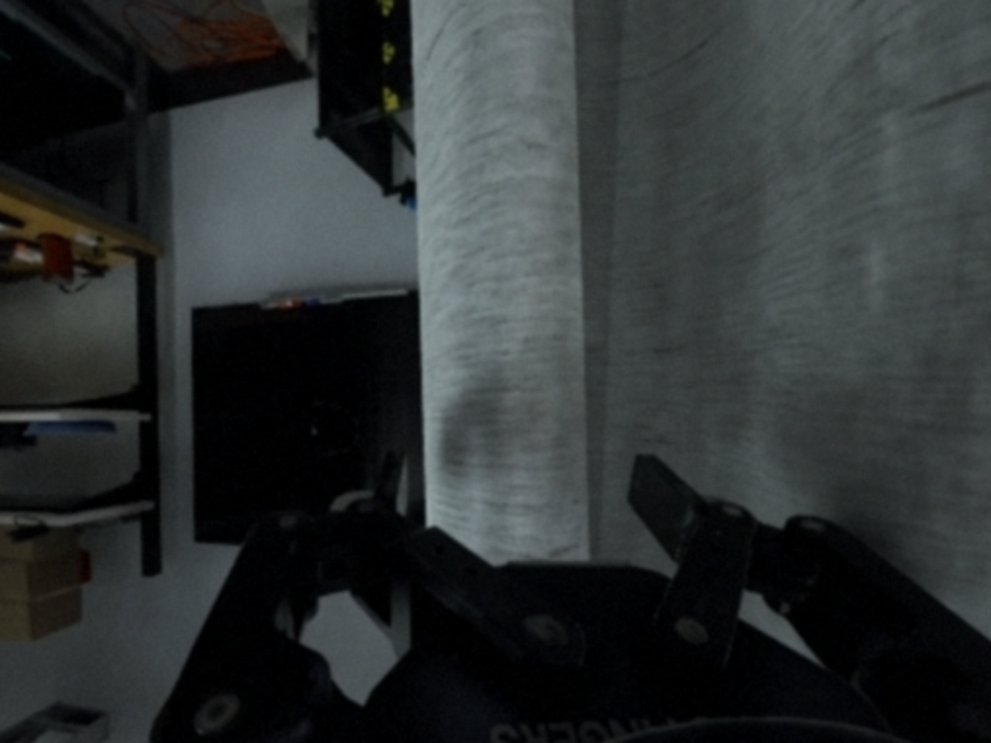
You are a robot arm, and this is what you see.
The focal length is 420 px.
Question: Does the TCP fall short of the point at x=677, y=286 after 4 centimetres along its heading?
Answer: Yep.

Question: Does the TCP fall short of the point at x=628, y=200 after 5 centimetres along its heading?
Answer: Yep.

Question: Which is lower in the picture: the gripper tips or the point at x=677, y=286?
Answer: The gripper tips.

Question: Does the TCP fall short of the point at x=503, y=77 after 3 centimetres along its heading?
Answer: Nope.

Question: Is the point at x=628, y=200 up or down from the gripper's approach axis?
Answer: up

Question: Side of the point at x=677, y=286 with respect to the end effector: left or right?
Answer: right

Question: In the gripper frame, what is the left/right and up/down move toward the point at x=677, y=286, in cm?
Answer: right: 8.8; up: 6.4

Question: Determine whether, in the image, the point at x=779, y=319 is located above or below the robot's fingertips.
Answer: Above.

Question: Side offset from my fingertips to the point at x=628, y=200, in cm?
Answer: right: 6.9

